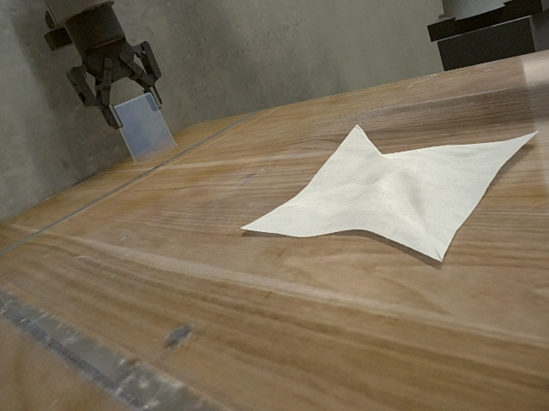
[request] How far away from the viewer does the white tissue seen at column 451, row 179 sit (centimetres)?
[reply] Maybe 27.2 cm.
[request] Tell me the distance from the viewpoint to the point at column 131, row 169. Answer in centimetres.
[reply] It's roughly 74.6 cm from the lens.
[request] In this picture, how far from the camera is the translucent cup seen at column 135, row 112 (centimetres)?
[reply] That's 73.1 cm.
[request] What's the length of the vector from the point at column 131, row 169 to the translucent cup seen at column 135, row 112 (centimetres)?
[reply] Straight line: 8.8 cm.
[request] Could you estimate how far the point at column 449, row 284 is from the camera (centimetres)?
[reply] 19.4 cm from the camera.
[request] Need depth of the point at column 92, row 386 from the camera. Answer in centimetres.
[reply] 22.6 cm, roughly.
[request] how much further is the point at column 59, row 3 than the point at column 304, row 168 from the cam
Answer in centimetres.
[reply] Roughly 25.7 cm farther from the camera.
